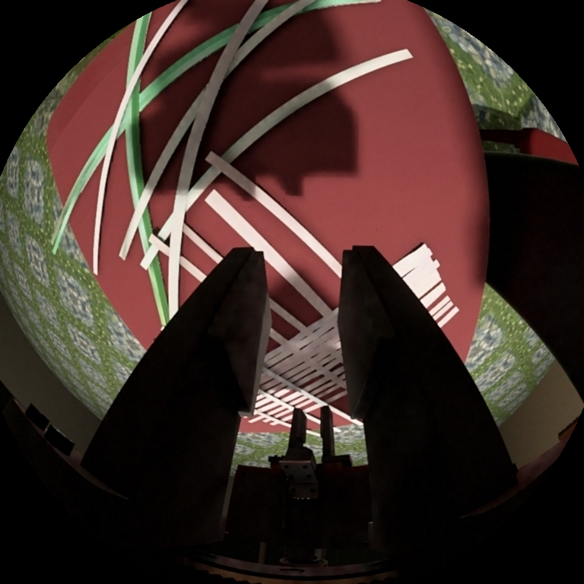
**Question:** The straight white strip at <310, 397> — depth, in centimeters?
**Answer:** 26.8

**Question:** Could you tell me the side and height adjustment to line the gripper up with the straight white strip at <310, 397>, in centimeters?
**Answer:** 1.6 right; 22.8 down

**Question:** To get the tool pointing straight at the white strip at <254, 134>, which way do I go and by how much, in centimeters?
**Answer:** 3.5 left; 6.4 up

**Question:** Identify whether the end effector should move up or down in the wrist image to point at the long white strip at <114, 131>.
**Answer:** up

**Question:** Would you say the long white strip at <114, 131> is left or right of the gripper?
**Answer:** left

**Question:** From the tips of the fingers, how far forward along the approach axis is the long white strip at <114, 131>, in centimeters?
**Answer:** 9.8

**Question:** Is the separation between pixel <305, 200> and the tool tip below 4 cm? Yes or no?
**Answer:** no

**Question:** how far do I still have to push forward to be even with the white strip at <254, 134>
I need it in centimeters.
**Answer:** 9.7

